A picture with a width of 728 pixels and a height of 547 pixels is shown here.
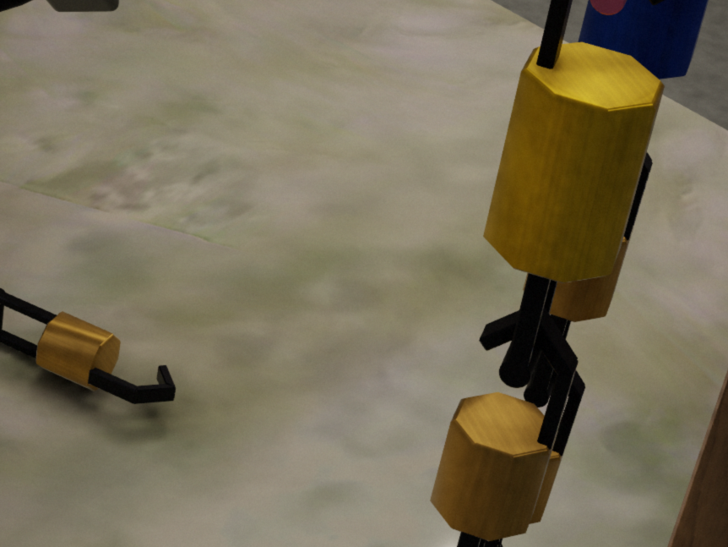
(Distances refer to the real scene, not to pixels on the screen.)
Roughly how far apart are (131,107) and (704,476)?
1.577 feet

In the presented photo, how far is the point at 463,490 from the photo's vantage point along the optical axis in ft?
1.328

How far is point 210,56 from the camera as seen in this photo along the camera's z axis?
0.923m

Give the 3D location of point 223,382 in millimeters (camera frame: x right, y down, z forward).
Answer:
(-49, 38, 734)

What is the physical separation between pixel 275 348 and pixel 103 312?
64mm

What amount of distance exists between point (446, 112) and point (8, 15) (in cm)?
19.7

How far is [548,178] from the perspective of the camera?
362mm

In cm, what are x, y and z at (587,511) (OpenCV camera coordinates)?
(7.6, 8.1, 71.0)

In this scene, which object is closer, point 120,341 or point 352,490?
point 352,490

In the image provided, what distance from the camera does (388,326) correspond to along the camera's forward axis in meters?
0.778

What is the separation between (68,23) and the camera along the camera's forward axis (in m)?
0.925

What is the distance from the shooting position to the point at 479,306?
80.0 centimetres

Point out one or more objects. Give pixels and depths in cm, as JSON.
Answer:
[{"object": "yellow counterpoise", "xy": [589, 112], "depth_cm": 35.3}, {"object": "weight", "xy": [487, 445], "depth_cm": 39.9}]

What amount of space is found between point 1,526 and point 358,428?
0.135 m

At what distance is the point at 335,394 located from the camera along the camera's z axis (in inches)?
29.11

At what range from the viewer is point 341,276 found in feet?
2.626

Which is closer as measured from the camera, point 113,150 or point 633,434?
point 633,434

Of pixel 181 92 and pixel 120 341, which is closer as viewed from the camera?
pixel 120 341
